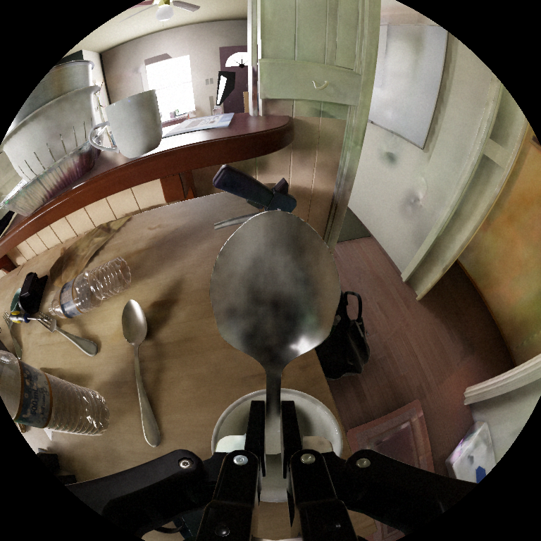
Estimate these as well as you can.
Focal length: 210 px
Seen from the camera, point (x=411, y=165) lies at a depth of 106.0 centimetres.
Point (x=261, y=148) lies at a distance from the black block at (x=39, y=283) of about 58.5 centimetres.
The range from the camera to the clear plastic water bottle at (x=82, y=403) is 12.0 centimetres.
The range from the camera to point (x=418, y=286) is 129.8 centimetres.
